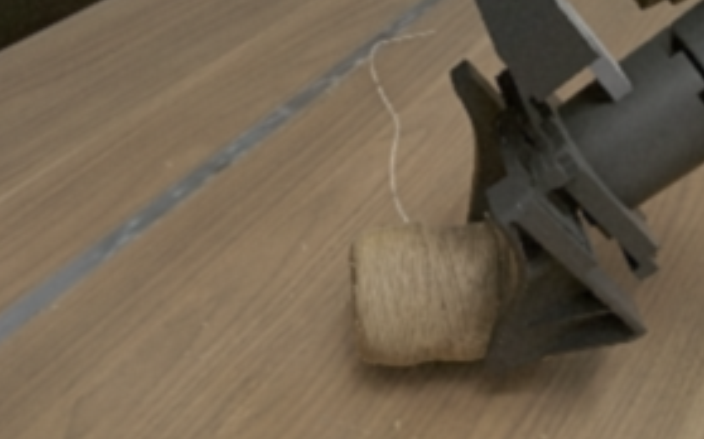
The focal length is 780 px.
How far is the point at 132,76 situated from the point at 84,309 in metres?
0.258

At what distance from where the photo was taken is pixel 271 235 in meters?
0.507

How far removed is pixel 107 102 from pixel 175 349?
0.883 feet

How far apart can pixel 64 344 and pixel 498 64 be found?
407 mm

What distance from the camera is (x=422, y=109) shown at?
609 millimetres

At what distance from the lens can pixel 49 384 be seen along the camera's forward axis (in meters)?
0.425

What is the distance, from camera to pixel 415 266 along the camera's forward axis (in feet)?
1.203

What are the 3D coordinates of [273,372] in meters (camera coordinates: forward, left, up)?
(0.426, 0.043, -0.084)

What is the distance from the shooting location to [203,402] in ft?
1.353

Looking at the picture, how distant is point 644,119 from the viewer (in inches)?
12.19

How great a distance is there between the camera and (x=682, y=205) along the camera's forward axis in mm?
516

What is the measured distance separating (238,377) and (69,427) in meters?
0.089

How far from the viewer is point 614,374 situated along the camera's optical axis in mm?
416

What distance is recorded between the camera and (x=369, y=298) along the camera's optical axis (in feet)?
1.195

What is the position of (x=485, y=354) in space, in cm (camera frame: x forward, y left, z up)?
(37.4, -6.5, -6.6)

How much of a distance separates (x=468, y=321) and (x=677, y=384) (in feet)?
0.439

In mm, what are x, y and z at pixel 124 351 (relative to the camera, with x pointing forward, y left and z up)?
(440, 127, -75)
